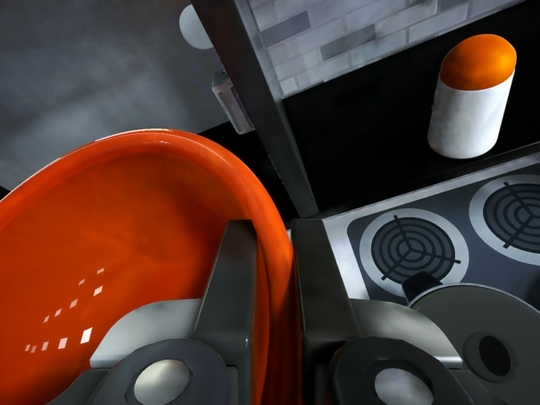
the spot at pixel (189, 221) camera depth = 11 centimeters
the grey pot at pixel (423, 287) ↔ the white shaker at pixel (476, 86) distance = 20 centimeters
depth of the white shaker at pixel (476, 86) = 13 centimeters
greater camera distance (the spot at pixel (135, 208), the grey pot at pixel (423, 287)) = the grey pot at pixel (423, 287)
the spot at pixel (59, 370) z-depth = 10 centimeters
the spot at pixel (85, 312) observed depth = 11 centimeters
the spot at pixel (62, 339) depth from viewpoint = 10 centimeters
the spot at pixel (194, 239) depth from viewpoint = 11 centimeters
